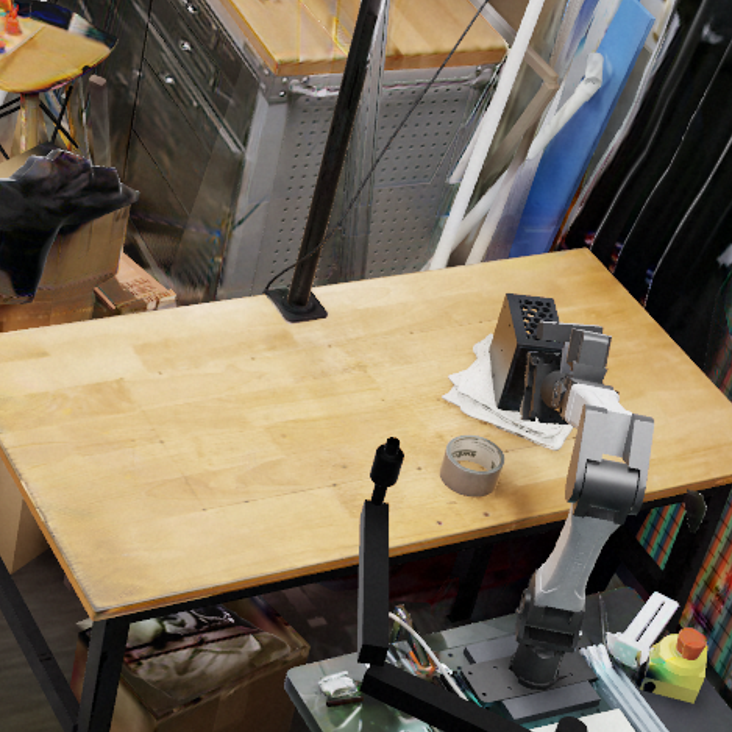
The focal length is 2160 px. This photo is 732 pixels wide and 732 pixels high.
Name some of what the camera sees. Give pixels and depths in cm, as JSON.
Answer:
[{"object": "white cloth", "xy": [467, 389], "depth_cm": 341.4}, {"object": "white bracket", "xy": [628, 642], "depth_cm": 310.1}, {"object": "emergency stop button", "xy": [671, 670], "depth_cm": 299.9}]

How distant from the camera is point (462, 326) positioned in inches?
140.66

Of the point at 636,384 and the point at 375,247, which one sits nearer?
the point at 636,384

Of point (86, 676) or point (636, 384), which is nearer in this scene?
point (86, 676)

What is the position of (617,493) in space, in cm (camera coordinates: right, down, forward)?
(31.4, 16.0, 271.2)

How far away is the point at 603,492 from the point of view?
2711 millimetres

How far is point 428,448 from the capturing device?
129.90 inches

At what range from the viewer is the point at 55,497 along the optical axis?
119.69 inches

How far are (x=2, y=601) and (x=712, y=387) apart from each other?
1.21 metres

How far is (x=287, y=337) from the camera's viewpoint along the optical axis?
345.0cm

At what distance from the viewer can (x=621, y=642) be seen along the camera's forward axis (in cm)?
305.4

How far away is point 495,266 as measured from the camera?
12.261 ft

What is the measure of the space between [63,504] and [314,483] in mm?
381

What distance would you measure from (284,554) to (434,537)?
23.5 cm

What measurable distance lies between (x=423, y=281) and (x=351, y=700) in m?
0.97

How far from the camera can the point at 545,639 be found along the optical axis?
2.93 metres

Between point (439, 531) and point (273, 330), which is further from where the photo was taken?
point (273, 330)

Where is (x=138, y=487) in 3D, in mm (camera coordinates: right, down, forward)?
(-326, 174, 3092)
